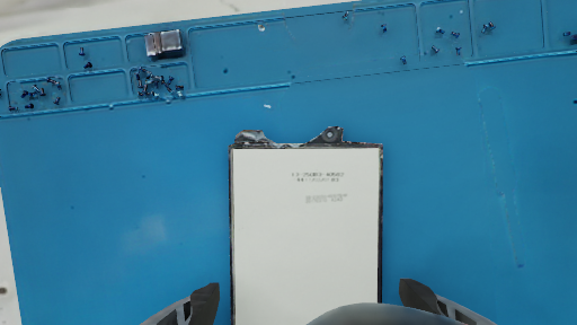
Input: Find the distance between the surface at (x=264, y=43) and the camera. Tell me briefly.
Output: About 185 mm.
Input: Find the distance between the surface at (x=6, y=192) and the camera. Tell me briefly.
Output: About 190 mm.
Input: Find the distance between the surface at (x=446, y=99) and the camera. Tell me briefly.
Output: About 187 mm.
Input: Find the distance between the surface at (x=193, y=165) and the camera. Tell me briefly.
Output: About 189 mm.
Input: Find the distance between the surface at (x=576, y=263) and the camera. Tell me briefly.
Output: About 193 mm.
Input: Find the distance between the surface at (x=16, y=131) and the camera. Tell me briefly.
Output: About 188 mm.
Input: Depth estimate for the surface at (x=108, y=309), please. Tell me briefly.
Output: 194 mm, roughly.
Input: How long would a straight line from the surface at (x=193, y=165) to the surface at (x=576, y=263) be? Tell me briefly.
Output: Estimated: 185 mm.
